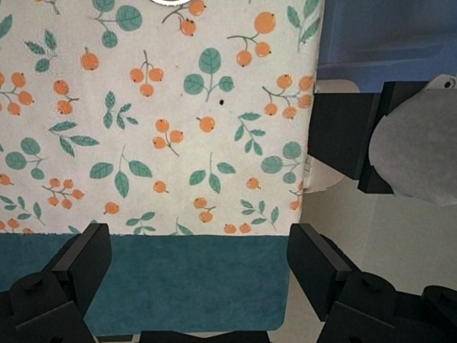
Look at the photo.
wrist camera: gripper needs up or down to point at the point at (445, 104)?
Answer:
up
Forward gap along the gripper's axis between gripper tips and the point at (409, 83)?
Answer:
278 mm
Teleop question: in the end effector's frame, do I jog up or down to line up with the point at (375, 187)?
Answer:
down
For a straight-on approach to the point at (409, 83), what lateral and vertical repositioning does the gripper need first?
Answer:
right: 301 mm, up: 83 mm
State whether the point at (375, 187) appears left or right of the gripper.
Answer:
right
